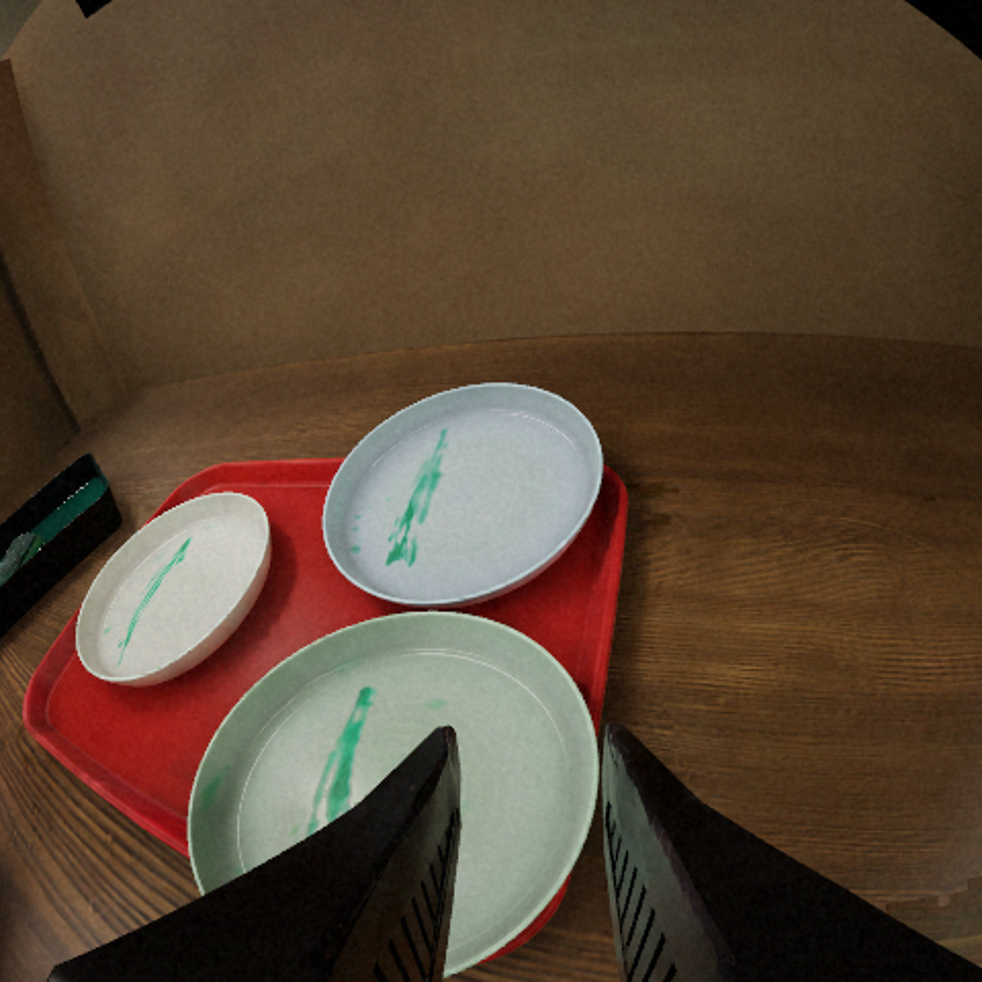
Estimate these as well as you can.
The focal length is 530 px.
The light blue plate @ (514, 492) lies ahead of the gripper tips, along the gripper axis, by 24.4 centimetres.
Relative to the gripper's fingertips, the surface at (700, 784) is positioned 7.4 centimetres right, 9.8 centimetres down and 7.1 centimetres forward.
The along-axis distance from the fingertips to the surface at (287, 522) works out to 28.0 centimetres.
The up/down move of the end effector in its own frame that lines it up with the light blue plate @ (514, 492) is 2.3 centimetres down.
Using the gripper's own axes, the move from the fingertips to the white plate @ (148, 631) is 26.7 centimetres left, 11.2 centimetres down and 18.8 centimetres forward.
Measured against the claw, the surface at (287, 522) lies left.
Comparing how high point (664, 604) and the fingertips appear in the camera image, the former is higher.
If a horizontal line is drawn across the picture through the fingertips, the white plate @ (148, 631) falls above it.
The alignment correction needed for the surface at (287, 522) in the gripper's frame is 18.0 centimetres left and 5.9 centimetres down.
